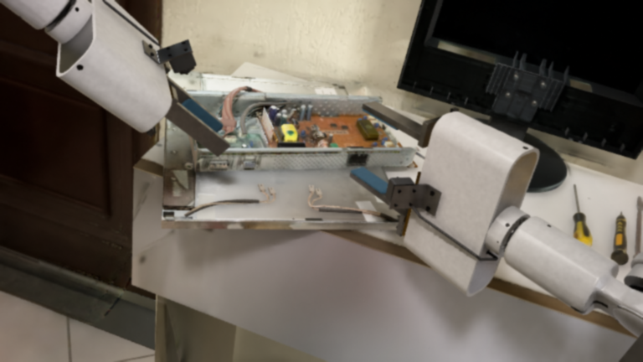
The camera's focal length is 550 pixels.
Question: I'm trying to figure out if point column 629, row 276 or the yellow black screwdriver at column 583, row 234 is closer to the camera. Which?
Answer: point column 629, row 276

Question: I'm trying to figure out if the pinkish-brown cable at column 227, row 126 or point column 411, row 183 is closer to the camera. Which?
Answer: point column 411, row 183

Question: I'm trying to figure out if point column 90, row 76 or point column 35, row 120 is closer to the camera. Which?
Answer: point column 90, row 76

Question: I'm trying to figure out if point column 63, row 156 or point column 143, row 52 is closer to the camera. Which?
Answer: point column 143, row 52

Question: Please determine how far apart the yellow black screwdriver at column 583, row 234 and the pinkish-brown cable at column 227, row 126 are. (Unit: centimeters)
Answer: 50.1 centimetres

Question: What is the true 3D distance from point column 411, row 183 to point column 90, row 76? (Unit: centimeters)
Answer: 30.3 centimetres

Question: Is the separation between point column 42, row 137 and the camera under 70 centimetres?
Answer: no

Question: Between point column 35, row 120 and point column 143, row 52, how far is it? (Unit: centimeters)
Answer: 113.5 centimetres

